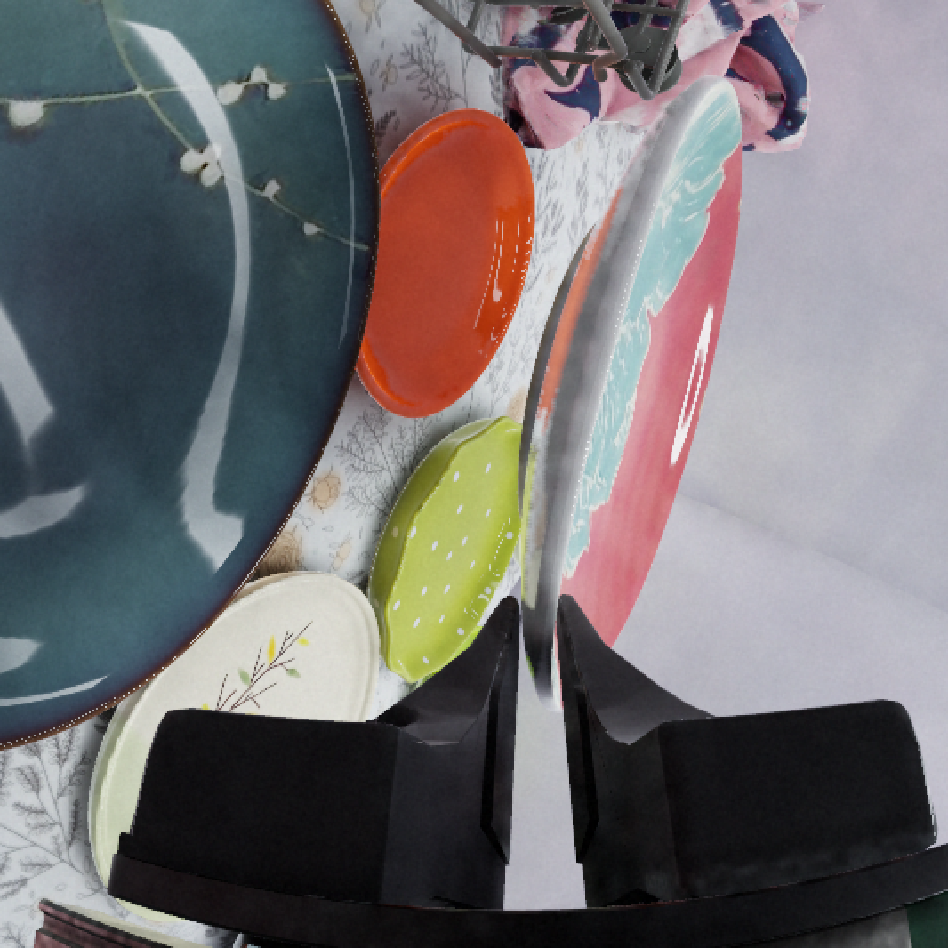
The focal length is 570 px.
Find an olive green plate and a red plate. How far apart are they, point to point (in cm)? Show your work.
Olive green plate: at (463, 488), depth ≈ 37.6 cm
Red plate: at (607, 363), depth ≈ 8.9 cm
Offset in the image plane ≈ 6.9 cm
Depth offset = 37.6 - 8.9 = 28.7 cm
Distance = sqrt(offset in the image plane^2 + depth offset^2) = sqrt(6.9^2 + 28.7^2) = 29.5 cm
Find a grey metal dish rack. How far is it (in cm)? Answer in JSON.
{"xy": [655, 59], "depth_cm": 16.3}
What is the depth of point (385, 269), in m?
0.216
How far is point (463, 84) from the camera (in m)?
0.200
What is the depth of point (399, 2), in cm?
14.1
